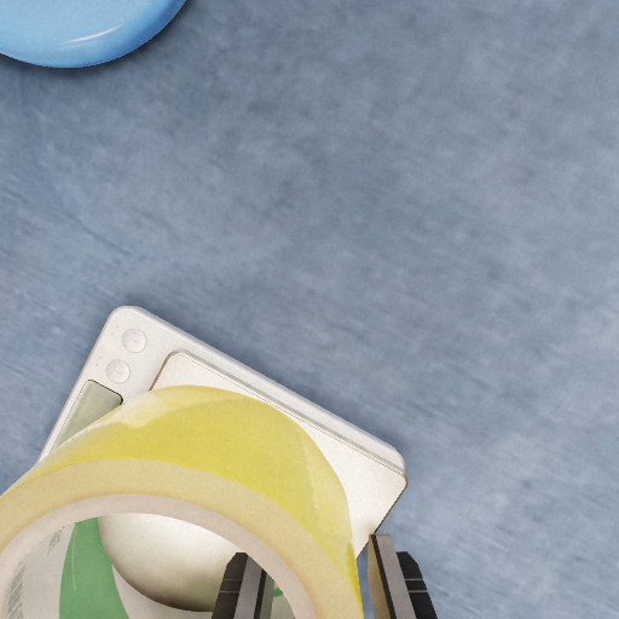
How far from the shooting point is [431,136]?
0.138 meters

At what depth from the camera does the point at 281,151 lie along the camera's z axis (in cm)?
14.0

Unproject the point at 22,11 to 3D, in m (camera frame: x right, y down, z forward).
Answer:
(-0.090, -0.093, 0.120)

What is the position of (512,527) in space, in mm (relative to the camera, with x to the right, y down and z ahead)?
(86, 93, 164)

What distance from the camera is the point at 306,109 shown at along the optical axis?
137mm

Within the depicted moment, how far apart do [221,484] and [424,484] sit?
0.342ft

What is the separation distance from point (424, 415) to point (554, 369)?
5.4 centimetres

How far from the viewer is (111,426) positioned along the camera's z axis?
0.340 ft

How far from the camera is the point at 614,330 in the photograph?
0.490 feet

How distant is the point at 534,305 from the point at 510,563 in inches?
4.45

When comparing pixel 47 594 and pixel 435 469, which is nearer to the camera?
pixel 47 594

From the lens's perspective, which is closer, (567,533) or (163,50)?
(163,50)

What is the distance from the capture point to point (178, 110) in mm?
137

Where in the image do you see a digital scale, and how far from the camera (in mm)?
[162,347], 141 mm

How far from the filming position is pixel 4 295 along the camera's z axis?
14.9 centimetres

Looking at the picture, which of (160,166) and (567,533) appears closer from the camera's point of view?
(160,166)

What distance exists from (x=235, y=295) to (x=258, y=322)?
0.044 feet

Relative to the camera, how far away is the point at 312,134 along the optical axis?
5.45 inches
